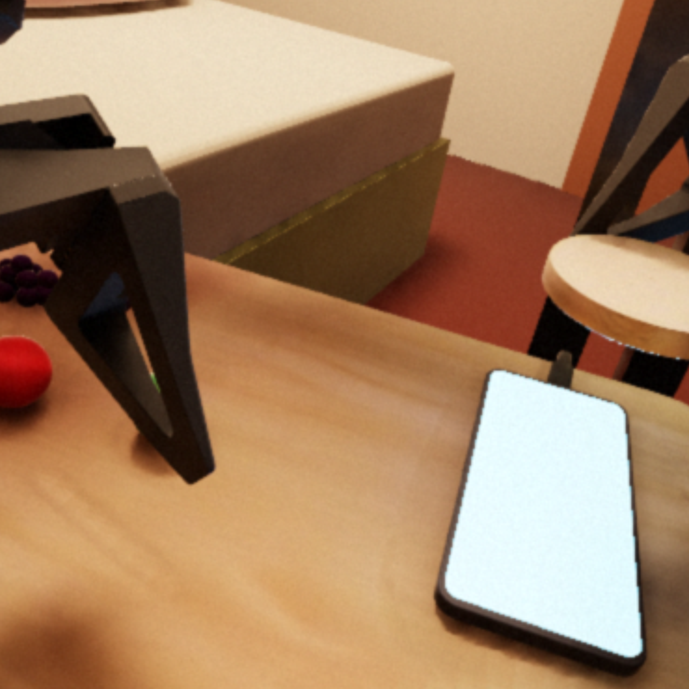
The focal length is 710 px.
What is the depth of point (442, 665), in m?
0.231
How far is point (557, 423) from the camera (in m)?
0.340
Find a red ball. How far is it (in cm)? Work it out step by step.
Location: (10, 360)
Edge pixels: (13, 335), (13, 407)
Size in the image = 407 - 335 = 72 px
True size ≈ 2.9 cm
Depth = focal length · true size / size in the image = 710 · 2.9 / 72 = 28.6 cm
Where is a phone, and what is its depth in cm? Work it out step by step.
Location: (533, 531)
Edge pixels: (456, 497), (638, 541)
Size in the image = √((638 - 456)² + (541 - 497)²) = 187 px
True size ≈ 7.4 cm
Depth = focal length · true size / size in the image = 710 · 7.4 / 187 = 28.1 cm
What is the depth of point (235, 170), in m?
1.070
